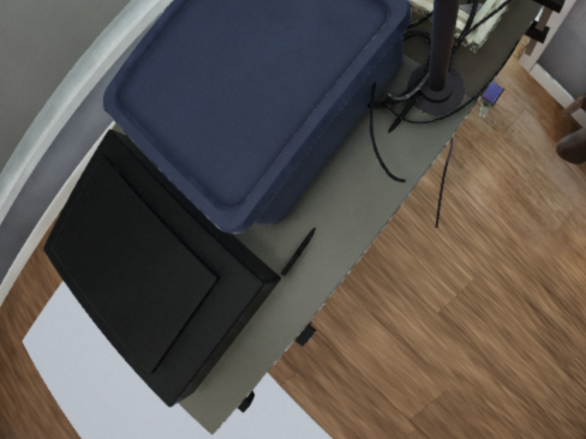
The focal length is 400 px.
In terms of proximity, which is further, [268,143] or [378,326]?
[378,326]

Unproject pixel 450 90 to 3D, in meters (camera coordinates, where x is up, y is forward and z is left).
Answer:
(0.216, 0.602, -0.264)

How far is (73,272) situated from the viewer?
0.711 meters

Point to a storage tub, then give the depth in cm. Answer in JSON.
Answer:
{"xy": [204, 110], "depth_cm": 58.1}

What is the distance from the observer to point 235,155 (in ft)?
1.837

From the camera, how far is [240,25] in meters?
0.574

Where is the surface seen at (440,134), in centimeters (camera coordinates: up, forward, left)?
(14.2, 62.6, -24.9)

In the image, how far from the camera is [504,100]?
1.249m

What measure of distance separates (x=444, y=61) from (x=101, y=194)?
637 millimetres

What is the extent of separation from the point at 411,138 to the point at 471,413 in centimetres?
115.0

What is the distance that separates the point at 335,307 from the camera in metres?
1.406

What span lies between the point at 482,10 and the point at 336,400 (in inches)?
53.22

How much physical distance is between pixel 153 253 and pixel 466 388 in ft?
3.888

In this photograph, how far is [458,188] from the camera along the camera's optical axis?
129.5 cm

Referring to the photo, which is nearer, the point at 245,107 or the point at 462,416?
the point at 245,107

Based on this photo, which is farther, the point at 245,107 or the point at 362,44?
the point at 245,107

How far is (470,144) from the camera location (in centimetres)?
128.6

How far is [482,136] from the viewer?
4.177 feet
